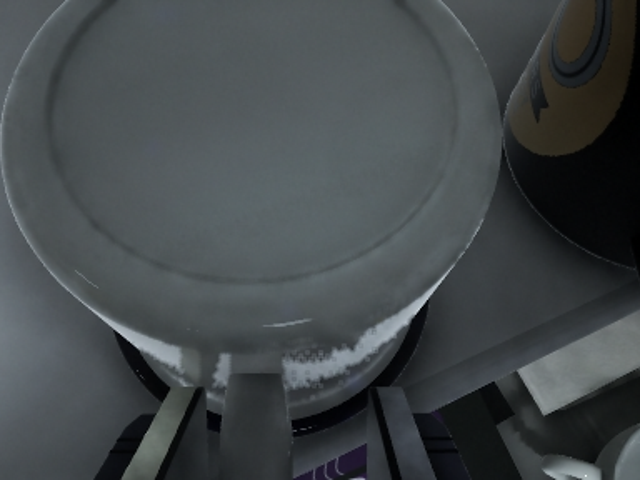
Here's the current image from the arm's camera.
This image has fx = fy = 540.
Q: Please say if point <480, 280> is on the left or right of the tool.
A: right
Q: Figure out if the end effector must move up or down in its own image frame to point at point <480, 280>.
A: up
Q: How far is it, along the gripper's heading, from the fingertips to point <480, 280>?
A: 2.0 inches
